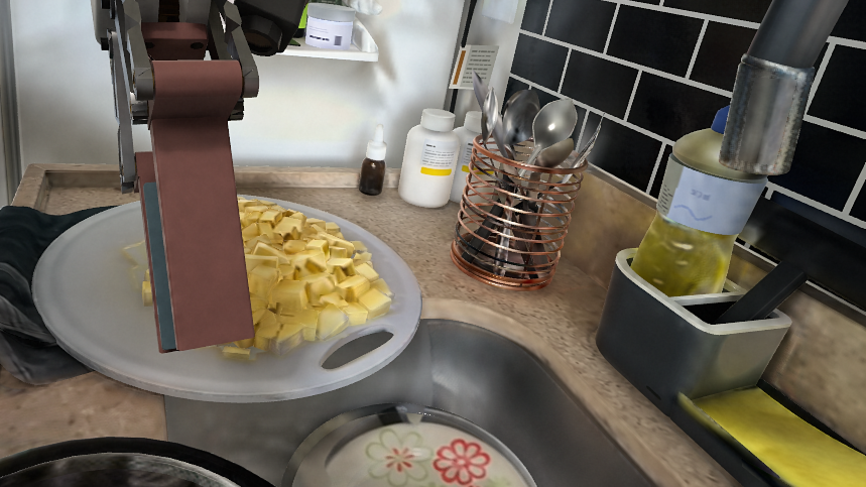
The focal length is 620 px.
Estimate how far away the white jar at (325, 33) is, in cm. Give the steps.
Actual size ≈ 5.1 cm
Endpoints: (306, 31), (350, 37)
Size in pixels = √((350 - 306)² + (37 - 31)²) = 44 px
Depth = focal length · actual size / size in pixels = 620 · 5.1 / 44 = 71.9 cm
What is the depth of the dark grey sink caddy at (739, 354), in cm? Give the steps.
Actual size ≈ 11.4 cm
Endpoints: (676, 425), (780, 311)
Size in pixels = √((780 - 676)² + (425 - 311)²) = 154 px
Depth = focal length · actual size / size in pixels = 620 · 11.4 / 154 = 45.9 cm
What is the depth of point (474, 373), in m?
0.585
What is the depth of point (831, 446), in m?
0.399
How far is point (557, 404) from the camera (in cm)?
50.9
